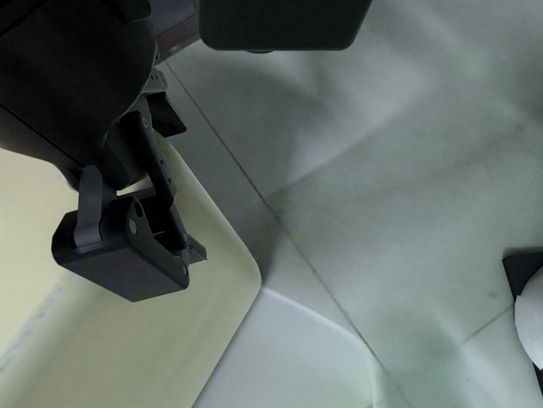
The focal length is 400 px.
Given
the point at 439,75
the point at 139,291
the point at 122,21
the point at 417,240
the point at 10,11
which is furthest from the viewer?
the point at 439,75

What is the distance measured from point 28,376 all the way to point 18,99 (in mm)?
135

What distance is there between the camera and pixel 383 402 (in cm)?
44.7

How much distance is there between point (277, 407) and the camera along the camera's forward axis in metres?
0.46

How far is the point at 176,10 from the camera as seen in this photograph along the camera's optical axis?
2.414 feet

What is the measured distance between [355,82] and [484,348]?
0.40m

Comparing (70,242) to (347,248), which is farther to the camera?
(347,248)

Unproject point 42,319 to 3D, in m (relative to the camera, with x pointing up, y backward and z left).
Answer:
(-0.052, -0.180, 0.104)

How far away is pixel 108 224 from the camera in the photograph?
5.27 inches

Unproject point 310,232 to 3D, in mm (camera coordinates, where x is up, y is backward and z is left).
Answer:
(-39, -534, -52)

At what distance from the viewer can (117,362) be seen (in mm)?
247

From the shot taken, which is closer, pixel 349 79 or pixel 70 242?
pixel 70 242

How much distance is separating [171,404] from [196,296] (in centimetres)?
13.2

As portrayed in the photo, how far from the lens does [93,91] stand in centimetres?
12.0

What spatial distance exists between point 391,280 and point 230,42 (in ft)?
1.51

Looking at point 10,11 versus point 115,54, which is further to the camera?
point 115,54

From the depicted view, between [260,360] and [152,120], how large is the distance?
339 mm

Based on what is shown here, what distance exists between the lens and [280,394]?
465 millimetres

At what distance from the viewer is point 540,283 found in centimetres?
43.2

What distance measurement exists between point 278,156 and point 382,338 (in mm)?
282

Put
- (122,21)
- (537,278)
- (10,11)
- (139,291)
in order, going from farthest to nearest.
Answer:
(537,278)
(139,291)
(122,21)
(10,11)

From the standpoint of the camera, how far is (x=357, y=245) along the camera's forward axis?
1.701ft

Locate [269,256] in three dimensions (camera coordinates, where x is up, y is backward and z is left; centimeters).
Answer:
(-7.0, -53.0, 0.3)
